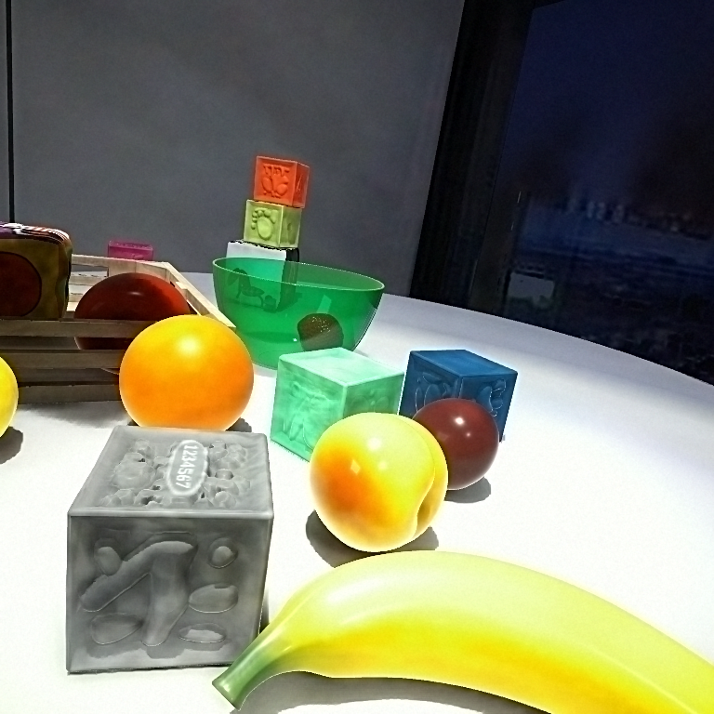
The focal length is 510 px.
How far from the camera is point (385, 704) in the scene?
0.155 m

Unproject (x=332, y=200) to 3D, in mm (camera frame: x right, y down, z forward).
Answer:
(-63, -399, 1308)

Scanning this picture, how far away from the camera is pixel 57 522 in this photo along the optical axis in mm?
211

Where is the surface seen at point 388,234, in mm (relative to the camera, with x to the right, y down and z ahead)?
(87, -340, 1429)

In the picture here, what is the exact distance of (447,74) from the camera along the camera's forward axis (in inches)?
54.05

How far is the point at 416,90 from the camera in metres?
1.338

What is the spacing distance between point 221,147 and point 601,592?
44.95 inches

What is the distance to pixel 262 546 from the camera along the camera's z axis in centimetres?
14.9

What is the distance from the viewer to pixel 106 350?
32.4cm

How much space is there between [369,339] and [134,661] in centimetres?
47.5

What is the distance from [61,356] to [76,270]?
2.839 ft

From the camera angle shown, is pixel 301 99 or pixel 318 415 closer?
pixel 318 415

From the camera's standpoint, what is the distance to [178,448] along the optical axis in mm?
175

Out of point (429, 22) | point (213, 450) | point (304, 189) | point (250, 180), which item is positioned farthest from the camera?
point (429, 22)

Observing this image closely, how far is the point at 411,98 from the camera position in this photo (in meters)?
1.337

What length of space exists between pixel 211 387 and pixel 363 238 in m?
1.181

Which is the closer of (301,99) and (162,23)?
(162,23)
